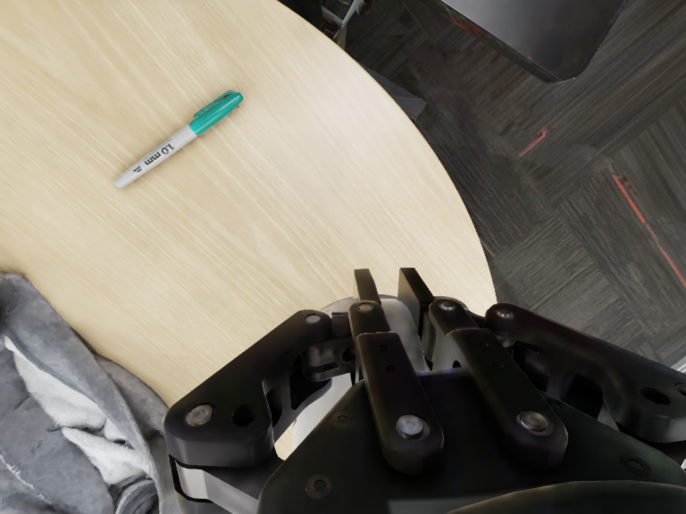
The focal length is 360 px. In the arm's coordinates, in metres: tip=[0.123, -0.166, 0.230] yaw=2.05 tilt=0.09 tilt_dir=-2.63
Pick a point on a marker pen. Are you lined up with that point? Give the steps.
Marker pen: pixel (182, 140)
Where the gripper would land: (350, 223)
Error right in the picture: about -0.144 m
Error up in the picture: about 0.076 m
Picture right, in the arm's axes = (cos(yaw), sin(yaw)) = (cos(2.05), sin(2.05)) = (-0.461, 0.887)
Picture up, in the arm's axes = (-sin(yaw), cos(yaw)) = (-0.887, -0.461)
Move = error right * picture right + error up * picture up = -0.144 * (-0.461, 0.887) + 0.076 * (-0.887, -0.461) = (-0.001, -0.163) m
Goal = tip + move = (0.123, -0.166) + (-0.001, -0.163) = (0.122, -0.329) m
Distance to move = sqrt((-0.001)^2 + (-0.163)^2) = 0.163 m
Lined up (within 0.02 m)? 0.163 >= 0.02, so no
